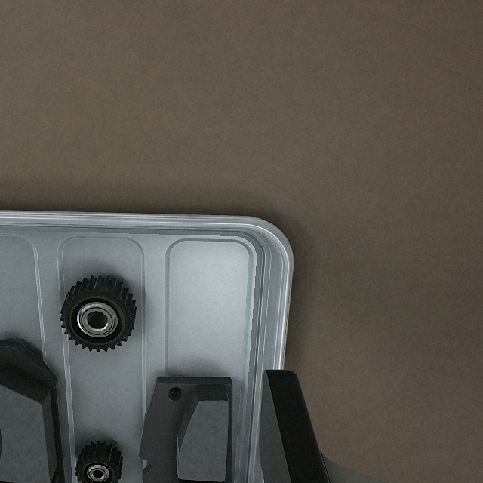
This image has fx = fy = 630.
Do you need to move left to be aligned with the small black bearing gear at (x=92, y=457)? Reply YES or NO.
YES
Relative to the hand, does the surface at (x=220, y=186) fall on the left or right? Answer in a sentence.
Relative to the end effector, the surface at (x=220, y=186) falls on the right.
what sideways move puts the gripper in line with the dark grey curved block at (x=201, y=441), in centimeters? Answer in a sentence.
Laterally, the dark grey curved block at (x=201, y=441) lies away from the gripper tips by 2.0 cm right.
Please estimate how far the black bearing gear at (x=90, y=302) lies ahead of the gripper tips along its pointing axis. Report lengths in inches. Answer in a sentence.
Ignoring sideways offset, the black bearing gear at (x=90, y=302) is ahead of the fingertips along the approach axis by 4.0 in.
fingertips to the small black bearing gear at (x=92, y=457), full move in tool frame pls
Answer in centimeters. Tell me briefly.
Go 2.6 cm left, 11.2 cm down and 10.2 cm forward.
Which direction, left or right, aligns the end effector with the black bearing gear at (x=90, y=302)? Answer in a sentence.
The black bearing gear at (x=90, y=302) is positioned to the gripper's left.
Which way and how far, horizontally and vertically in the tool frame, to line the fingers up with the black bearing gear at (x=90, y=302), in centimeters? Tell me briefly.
The gripper should go 2.3 cm left and 3.5 cm down.
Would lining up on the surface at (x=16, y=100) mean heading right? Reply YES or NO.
NO
